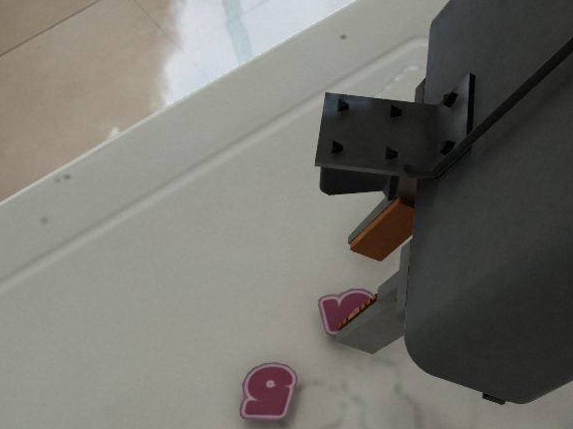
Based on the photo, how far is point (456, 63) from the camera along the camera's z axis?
0.302 m

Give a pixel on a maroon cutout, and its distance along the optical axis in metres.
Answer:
[269, 379], 0.372 metres

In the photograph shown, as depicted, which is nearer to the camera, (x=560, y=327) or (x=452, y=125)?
(x=560, y=327)

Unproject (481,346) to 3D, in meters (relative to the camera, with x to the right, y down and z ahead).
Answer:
(0.050, 0.034, 0.248)

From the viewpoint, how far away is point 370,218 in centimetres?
36.7

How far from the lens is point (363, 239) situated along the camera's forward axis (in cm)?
36.9

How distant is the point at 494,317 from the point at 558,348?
0.067 ft

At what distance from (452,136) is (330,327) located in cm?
12.5

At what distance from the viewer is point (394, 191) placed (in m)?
0.295

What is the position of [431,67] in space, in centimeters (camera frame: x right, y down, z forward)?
(4.7, -4.8, 32.0)

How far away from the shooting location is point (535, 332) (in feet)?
0.780

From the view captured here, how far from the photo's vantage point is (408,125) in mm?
293

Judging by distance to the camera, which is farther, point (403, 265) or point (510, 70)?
point (403, 265)

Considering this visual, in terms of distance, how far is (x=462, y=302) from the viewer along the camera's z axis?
245mm

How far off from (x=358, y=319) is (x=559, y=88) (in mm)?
132

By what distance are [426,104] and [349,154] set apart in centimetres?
3.1

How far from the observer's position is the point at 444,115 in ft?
0.954
